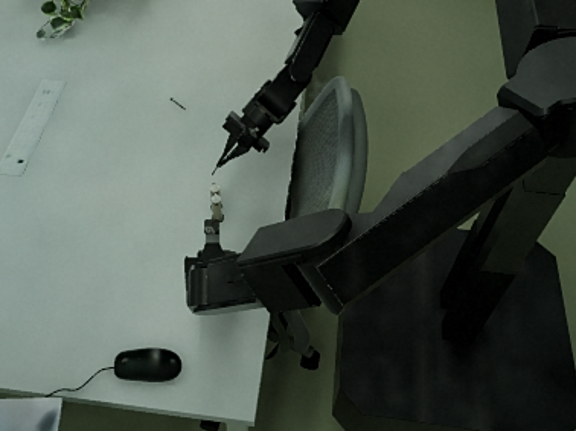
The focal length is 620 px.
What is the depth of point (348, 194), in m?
1.166
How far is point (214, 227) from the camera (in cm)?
106.2
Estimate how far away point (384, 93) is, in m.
2.608
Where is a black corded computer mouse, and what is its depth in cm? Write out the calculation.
Location: (153, 370)
Opposite edges: (114, 364), (182, 364)
Apparent size = 182 - 114 = 68 px
Physical size ≈ 11.7 cm
Distance from the camera = focal length * physical size / apparent size = 620 * 11.7 / 68 = 106.7 cm
